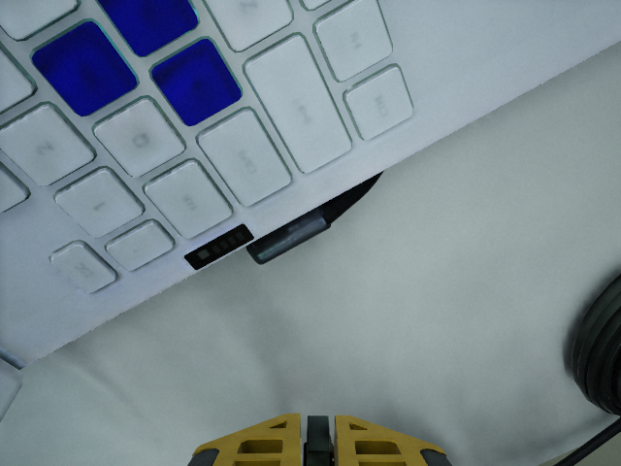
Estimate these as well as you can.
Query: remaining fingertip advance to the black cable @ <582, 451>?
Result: 13.0cm
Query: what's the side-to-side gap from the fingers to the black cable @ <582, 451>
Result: right by 16.6cm
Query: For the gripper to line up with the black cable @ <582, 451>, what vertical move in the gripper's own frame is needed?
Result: down by 12.4cm
